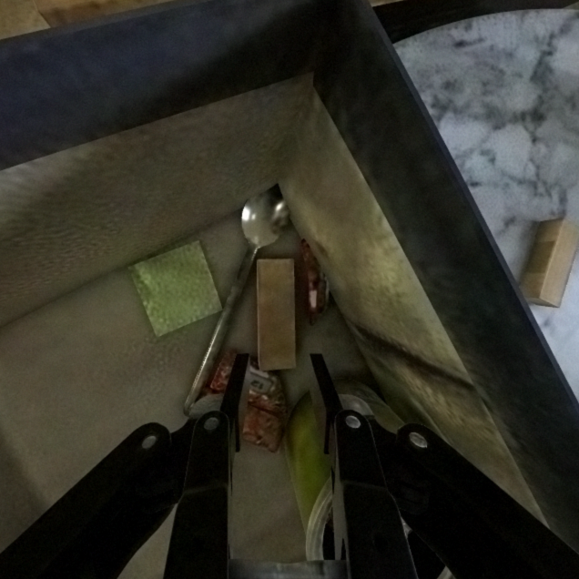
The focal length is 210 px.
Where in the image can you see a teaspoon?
(260, 213)

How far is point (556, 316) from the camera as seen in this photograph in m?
0.225

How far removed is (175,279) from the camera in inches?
5.36

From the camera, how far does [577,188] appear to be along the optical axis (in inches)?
8.52

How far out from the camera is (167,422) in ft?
0.488

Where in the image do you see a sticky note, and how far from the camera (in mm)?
(187, 297), 139 mm

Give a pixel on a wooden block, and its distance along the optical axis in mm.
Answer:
[271,350], 145 mm

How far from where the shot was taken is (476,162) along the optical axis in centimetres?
18.8

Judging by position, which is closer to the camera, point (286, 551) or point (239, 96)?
point (239, 96)

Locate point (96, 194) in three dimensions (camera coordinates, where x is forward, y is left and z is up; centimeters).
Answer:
(6.3, 6.8, 3.4)

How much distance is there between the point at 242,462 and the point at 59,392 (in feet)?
0.428

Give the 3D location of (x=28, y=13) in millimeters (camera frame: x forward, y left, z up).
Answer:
(566, 983, 1041)

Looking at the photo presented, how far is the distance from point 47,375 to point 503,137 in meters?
0.403

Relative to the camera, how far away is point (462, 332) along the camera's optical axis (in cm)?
7.1

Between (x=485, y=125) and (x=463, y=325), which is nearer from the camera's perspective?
(x=463, y=325)

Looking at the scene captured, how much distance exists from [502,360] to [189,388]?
16.1cm

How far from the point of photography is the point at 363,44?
4.1 centimetres

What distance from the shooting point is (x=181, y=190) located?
84 mm

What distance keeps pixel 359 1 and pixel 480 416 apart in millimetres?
128

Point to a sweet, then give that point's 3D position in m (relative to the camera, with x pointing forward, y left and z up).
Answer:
(318, 299), at (0.155, -0.018, -0.003)

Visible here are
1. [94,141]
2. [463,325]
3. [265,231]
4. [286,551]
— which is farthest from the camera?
[286,551]
